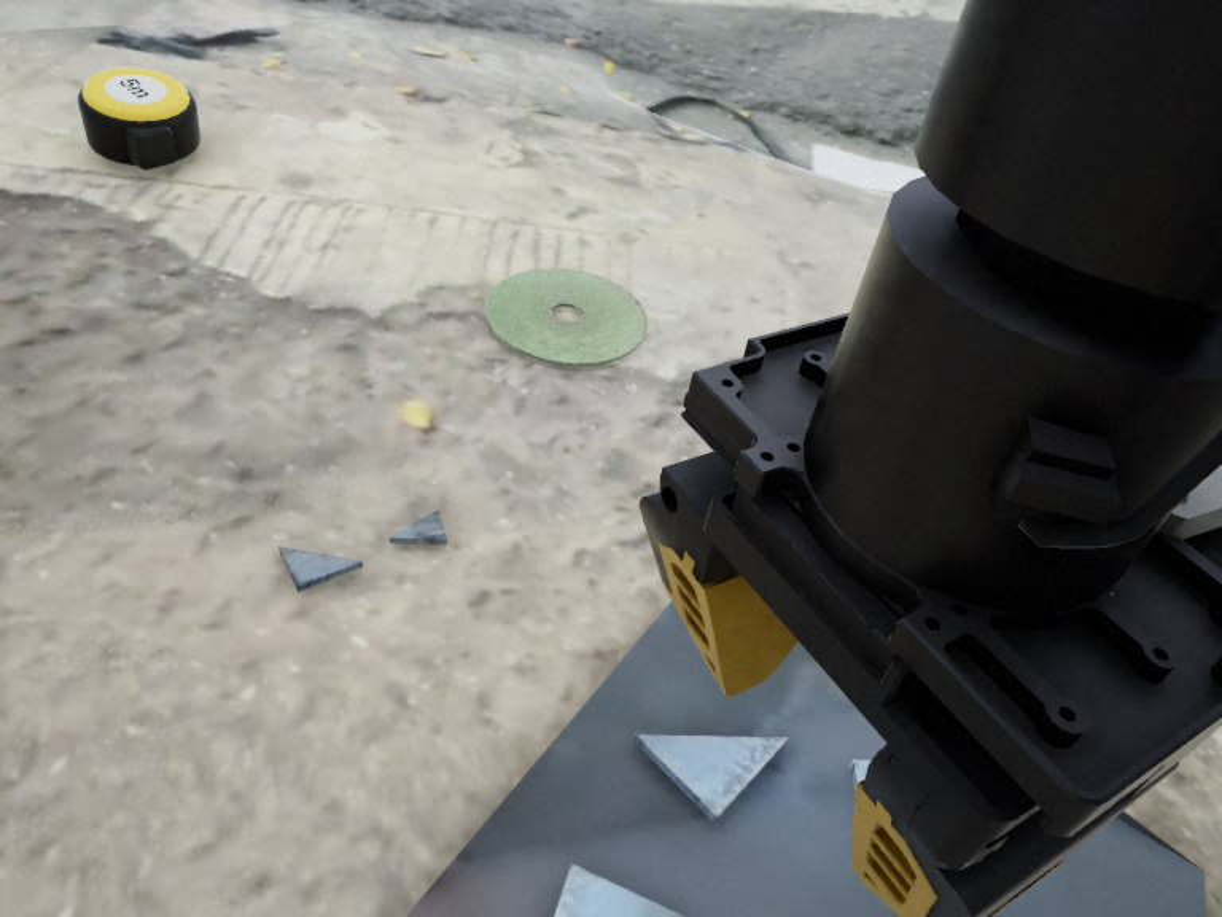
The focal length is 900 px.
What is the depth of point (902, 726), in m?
0.138
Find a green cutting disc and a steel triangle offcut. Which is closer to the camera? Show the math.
Green cutting disc: pixel (610, 320), depth: about 44.1 cm
Steel triangle offcut: pixel (734, 761), depth: about 25.6 cm
Depths: 25.6 < 44.1
Closer to the camera: steel triangle offcut
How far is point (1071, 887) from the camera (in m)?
0.246
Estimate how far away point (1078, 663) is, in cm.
13.6
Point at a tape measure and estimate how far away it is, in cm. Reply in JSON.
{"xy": [139, 131], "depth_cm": 46.6}
